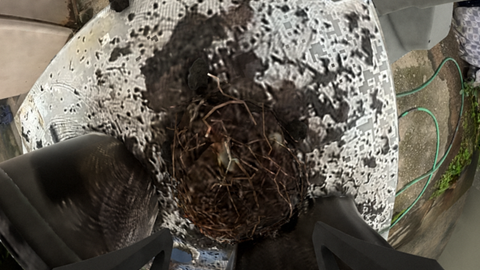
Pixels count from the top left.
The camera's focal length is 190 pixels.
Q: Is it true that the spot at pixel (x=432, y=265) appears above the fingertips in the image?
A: No.
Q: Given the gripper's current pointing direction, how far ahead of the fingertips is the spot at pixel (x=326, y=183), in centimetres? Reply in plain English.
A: The gripper's remaining advance to be level with the spot at pixel (x=326, y=183) is 9.1 centimetres.
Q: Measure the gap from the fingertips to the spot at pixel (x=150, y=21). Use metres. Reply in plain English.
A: The Euclidean distance from the gripper fingertips to the spot at pixel (x=150, y=21) is 0.193 metres.
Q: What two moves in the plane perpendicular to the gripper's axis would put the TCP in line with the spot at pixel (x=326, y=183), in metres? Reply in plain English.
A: To center the spot at pixel (x=326, y=183) on the tool axis, the gripper moves 0.095 metres to the right and 0.015 metres down.
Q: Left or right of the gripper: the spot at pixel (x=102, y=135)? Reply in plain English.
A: The spot at pixel (x=102, y=135) is positioned to the gripper's left.
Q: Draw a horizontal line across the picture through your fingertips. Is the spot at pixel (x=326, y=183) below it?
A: No.
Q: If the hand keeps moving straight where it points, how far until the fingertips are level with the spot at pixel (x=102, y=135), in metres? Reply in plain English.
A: The forward distance from the fingertips along the tool axis to the spot at pixel (x=102, y=135) is 0.079 metres.
